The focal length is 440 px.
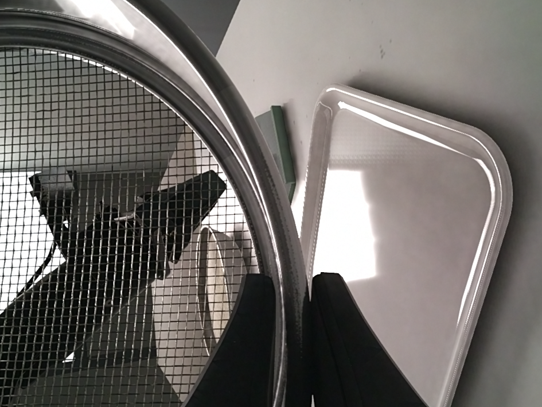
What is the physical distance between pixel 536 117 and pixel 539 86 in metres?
0.01

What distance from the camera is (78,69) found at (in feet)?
4.84

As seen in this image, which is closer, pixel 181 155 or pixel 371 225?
pixel 371 225

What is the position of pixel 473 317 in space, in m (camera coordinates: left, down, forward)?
(-0.095, 0.053, 0.207)

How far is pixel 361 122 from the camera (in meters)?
0.30

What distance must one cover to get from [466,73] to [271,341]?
193mm

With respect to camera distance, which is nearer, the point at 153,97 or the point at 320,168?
the point at 320,168

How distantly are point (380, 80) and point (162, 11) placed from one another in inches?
8.39

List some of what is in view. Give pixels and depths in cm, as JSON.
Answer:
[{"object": "silver metal sieve", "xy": [179, 73], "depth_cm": 13.0}]

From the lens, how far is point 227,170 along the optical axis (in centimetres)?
13.8

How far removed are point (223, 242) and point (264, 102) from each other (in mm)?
204

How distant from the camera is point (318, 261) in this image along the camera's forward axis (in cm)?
38.1

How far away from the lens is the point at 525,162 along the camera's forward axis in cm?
19.1

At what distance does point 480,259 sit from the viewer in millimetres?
212

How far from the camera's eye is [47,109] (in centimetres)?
173.2

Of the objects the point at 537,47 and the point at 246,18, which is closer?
the point at 537,47

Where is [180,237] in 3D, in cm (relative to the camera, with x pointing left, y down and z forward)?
(7.0, 2.6, 34.3)

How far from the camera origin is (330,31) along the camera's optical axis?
34.5cm
